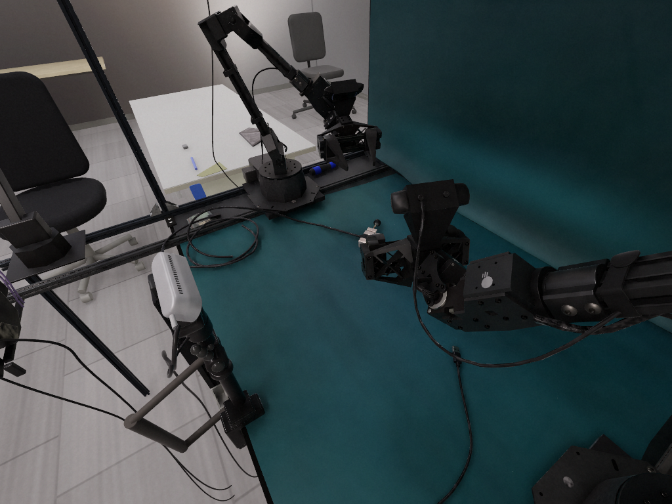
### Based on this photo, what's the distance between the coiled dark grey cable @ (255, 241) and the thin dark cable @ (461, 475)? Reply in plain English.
The estimated distance from the thin dark cable @ (461, 475) to the coiled dark grey cable @ (255, 241) is 0.627 m.

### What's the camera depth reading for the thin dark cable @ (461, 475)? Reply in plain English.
The thin dark cable @ (461, 475) has a depth from the camera of 0.411 m.

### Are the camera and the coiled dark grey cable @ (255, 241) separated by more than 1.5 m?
no

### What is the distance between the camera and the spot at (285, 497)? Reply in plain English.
Along the camera's viewing axis, the spot at (285, 497) is 0.405 m out.

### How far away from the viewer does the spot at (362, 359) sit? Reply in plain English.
The z-distance from the camera to the spot at (362, 359) is 0.547 m.

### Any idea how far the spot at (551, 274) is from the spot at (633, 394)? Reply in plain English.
Straight-line distance, the spot at (551, 274) to the spot at (633, 394): 0.430 m.

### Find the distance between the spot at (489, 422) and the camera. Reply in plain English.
From the lens, the spot at (489, 422) is about 0.460 m away.

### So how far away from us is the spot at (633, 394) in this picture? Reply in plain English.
Seen from the camera, the spot at (633, 394) lies at a depth of 0.481 m.

